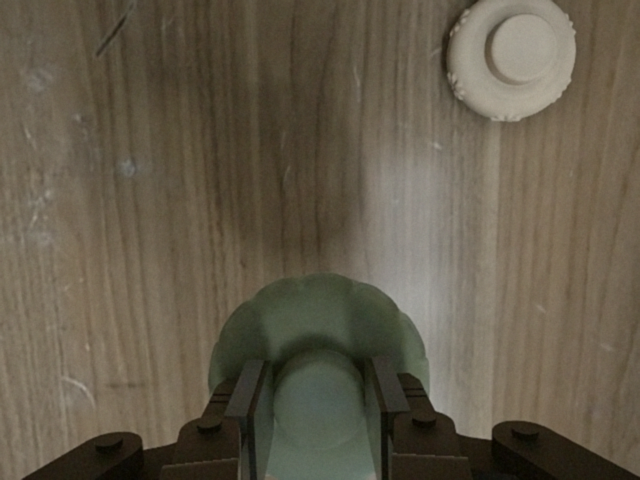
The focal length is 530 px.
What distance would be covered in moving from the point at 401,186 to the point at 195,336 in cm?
11.8

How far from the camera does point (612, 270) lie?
0.24 metres

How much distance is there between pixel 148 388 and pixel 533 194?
0.20 meters

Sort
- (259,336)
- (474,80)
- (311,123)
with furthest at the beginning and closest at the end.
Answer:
1. (311,123)
2. (474,80)
3. (259,336)

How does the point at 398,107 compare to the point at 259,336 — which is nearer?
the point at 259,336

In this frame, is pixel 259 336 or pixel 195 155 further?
pixel 195 155

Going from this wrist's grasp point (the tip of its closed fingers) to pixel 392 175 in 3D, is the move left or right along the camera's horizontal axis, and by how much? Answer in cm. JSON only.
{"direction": "right", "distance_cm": 3.3}

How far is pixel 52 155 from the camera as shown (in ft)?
0.79

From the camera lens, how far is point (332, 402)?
0.14 metres

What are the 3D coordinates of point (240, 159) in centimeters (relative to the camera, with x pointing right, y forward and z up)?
(-3.6, 24.0, 3.6)

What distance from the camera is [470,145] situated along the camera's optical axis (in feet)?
0.78

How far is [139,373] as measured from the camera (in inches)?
9.98

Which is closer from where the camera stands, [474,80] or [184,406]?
[474,80]

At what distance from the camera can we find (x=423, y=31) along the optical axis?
0.23m

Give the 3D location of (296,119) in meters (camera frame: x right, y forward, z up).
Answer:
(-0.010, 0.237, 0.053)

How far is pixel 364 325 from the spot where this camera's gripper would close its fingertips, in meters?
0.02

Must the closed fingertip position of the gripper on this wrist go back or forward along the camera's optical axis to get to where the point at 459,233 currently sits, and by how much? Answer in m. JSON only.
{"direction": "forward", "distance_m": 0.096}

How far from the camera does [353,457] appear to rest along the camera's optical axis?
0.515 feet

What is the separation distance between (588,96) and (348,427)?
0.18m

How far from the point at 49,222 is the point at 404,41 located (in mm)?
179

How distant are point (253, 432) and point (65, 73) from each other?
0.19 metres

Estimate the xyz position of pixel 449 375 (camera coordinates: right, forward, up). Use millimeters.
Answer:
(61, 251, -64)

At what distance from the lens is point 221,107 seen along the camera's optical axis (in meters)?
0.24

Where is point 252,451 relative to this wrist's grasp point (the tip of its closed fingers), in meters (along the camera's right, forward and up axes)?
(-0.014, -0.030, -0.002)

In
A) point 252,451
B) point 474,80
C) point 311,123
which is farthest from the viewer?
point 311,123

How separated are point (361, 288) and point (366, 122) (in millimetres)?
105

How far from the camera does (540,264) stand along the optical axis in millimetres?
243
